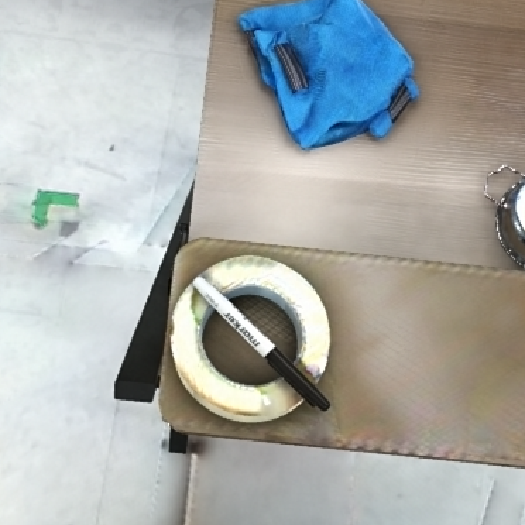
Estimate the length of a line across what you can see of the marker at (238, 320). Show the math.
Actual span ≈ 7.4 cm
Endpoints: (196, 278), (268, 351)
Apparent span = √((268 − 196)² + (351 − 278)²) = 103 px
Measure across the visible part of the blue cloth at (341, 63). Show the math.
Actual span ≈ 12.1 cm
Endpoints: (273, 92), (396, 40)
Apparent span = √((396 − 273)² + (92 − 40)²) = 134 px
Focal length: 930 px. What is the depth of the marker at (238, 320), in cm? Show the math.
Distance from the camera = focal length × actual span / apparent span = 930 × 7.4 / 103 = 66.8 cm
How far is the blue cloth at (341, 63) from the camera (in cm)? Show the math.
Distance from the camera = focal length × actual span / apparent span = 930 × 12.1 / 134 = 84.0 cm
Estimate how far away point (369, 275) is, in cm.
70.7
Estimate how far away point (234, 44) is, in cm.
88.1
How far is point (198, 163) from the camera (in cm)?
85.8
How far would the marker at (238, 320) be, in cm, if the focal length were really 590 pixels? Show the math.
Distance from the camera = focal length × actual span / apparent span = 590 × 7.4 / 103 = 42.4 cm
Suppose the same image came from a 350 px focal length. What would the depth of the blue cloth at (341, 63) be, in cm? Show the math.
Distance from the camera = focal length × actual span / apparent span = 350 × 12.1 / 134 = 31.6 cm
